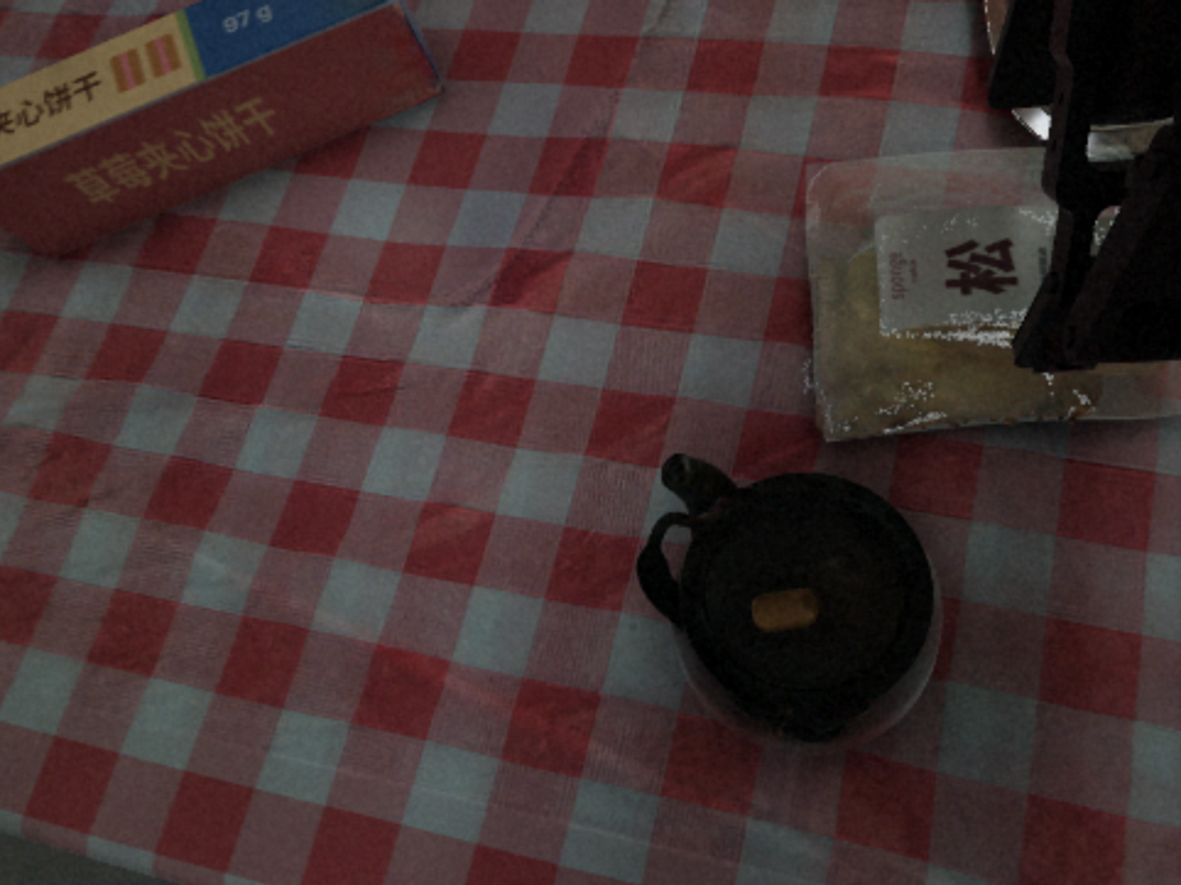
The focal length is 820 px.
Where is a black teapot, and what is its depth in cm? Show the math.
Pixel: (829, 719)
Opposite edges: (642, 590), (940, 632)
Size in the image = √((940 − 642)² + (632 − 590)²) = 301 px
Real size ≈ 9.1 cm
Depth = focal length × real size ÷ size in the image = 820 × 9.1 ÷ 301 = 24.8 cm
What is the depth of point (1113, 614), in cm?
28.6
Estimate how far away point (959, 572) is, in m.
0.297
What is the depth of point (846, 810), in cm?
28.0
